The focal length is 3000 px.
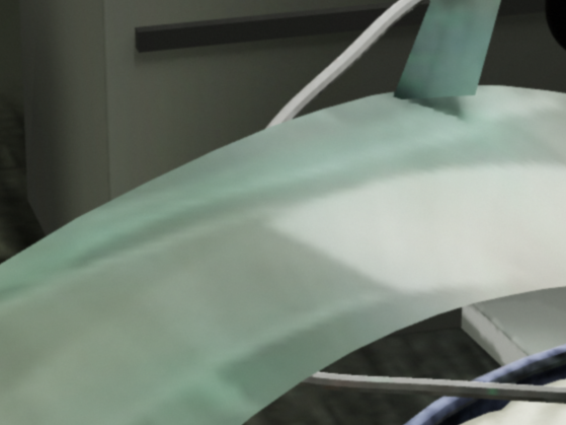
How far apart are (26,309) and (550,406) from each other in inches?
58.07

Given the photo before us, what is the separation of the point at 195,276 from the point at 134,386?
0.023 metres

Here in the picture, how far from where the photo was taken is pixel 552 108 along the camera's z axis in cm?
38.4

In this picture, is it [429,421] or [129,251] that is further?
[429,421]

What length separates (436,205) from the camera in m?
0.335

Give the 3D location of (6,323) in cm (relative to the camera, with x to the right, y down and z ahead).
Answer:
(-2.8, 1.1, 30.3)

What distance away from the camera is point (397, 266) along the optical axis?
1.035 feet

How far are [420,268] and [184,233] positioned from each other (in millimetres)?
25

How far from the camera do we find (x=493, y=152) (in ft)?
1.175

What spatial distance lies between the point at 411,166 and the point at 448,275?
2.8 centimetres

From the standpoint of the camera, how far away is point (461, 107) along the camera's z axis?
368 millimetres

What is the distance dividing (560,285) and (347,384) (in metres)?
0.195

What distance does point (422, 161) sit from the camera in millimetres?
346

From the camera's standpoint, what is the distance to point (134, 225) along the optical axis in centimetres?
32.0

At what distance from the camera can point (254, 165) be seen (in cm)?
33.5

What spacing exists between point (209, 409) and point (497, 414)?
1.492 meters

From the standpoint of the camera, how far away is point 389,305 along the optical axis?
1.003ft

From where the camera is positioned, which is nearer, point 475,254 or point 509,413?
point 475,254

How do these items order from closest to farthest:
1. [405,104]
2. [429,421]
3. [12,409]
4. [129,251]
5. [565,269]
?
[12,409]
[129,251]
[565,269]
[405,104]
[429,421]

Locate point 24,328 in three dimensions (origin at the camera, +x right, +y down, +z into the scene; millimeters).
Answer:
(-26, 12, 301)

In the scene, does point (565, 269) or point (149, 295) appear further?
point (565, 269)

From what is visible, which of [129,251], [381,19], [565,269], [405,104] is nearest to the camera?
[129,251]

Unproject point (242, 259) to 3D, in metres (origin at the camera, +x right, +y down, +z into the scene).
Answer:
(-0.004, 0.005, 0.312)
